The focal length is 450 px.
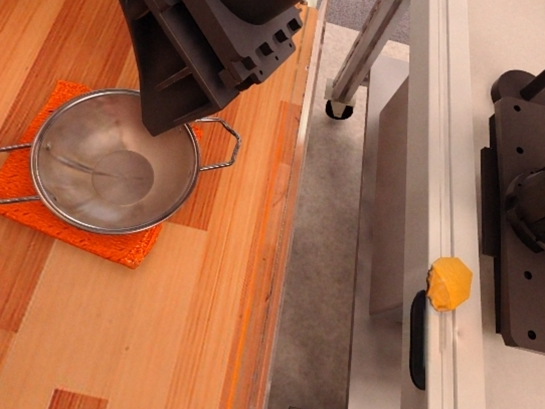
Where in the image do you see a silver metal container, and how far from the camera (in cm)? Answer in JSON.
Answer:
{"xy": [86, 191], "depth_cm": 28.2}

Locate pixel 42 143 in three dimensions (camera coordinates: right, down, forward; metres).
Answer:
(-0.134, -0.036, 0.260)

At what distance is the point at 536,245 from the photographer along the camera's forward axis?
1.042 ft

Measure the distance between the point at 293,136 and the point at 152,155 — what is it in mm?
104

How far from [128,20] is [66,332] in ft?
0.575

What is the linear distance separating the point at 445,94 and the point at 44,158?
318 mm

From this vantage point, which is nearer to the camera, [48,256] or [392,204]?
[48,256]

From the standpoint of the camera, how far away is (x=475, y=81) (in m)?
0.453

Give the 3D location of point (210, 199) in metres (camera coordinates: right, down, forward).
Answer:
(-0.042, -0.004, 0.305)

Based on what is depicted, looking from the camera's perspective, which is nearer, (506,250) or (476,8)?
(506,250)

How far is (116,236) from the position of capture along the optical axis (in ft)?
0.907

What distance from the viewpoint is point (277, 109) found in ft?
1.122

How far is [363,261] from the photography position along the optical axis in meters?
0.679

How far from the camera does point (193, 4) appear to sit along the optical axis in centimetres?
19.2

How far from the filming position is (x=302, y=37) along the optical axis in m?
0.372

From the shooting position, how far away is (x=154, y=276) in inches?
11.02

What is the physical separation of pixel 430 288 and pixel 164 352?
0.181 metres

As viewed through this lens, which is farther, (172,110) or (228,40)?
(172,110)
